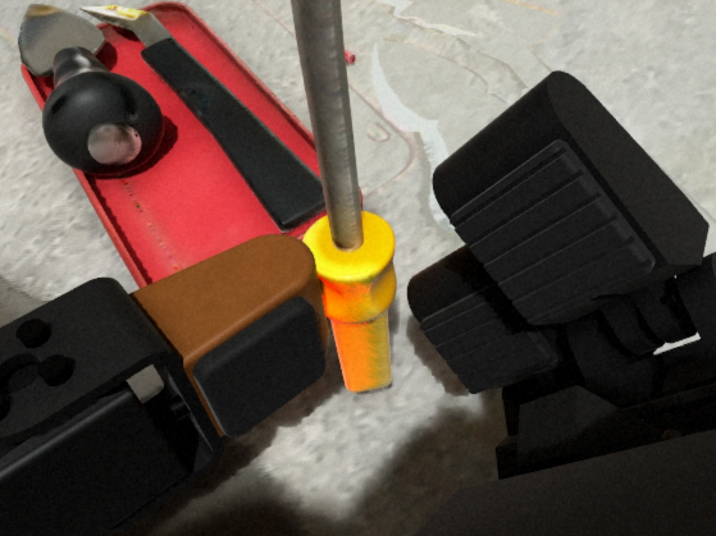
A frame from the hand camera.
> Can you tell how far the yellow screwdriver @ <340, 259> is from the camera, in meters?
approximately 0.107 m
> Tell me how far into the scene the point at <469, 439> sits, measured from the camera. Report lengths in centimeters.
approximately 15.6 cm
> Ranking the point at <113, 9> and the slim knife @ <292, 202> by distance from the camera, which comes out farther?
the point at <113, 9>
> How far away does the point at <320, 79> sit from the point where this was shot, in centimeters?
approximately 7.6 cm
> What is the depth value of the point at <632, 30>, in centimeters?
approximately 24.7 cm
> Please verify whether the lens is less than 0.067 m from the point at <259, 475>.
no
